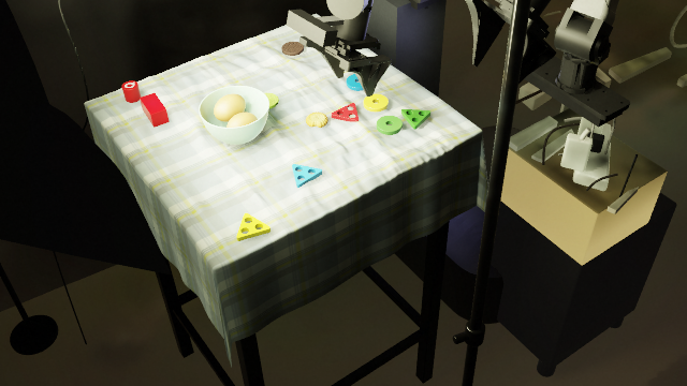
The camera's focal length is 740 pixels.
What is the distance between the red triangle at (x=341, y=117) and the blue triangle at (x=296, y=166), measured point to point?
0.15 m

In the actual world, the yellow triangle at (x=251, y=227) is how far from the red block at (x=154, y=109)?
0.33 m

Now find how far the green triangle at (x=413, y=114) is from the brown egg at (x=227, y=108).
0.32 m

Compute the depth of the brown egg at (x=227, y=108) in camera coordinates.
1.26 m

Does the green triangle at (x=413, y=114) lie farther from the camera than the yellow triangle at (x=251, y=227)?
yes

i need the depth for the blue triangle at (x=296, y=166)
1.21 m

